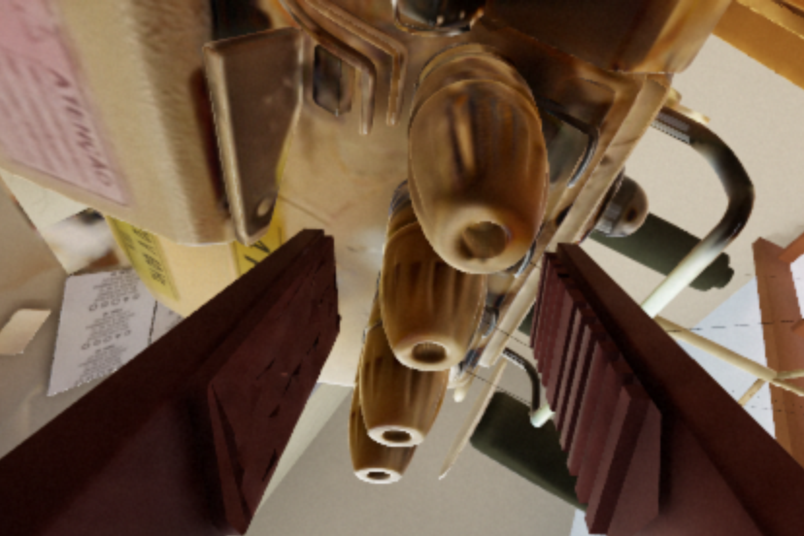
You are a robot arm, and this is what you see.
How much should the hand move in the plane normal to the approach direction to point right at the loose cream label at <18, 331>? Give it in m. 0.200 left, 0.066 down
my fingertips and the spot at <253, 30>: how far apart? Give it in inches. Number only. 2.8
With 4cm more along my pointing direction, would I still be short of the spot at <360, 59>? no
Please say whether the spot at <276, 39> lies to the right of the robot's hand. no
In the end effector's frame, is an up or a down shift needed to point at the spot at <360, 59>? up
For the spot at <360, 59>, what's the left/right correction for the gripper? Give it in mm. 16 left
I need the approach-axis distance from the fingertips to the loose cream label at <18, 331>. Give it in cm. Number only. 9.3
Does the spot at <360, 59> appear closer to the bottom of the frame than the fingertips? no
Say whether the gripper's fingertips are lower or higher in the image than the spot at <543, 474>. higher
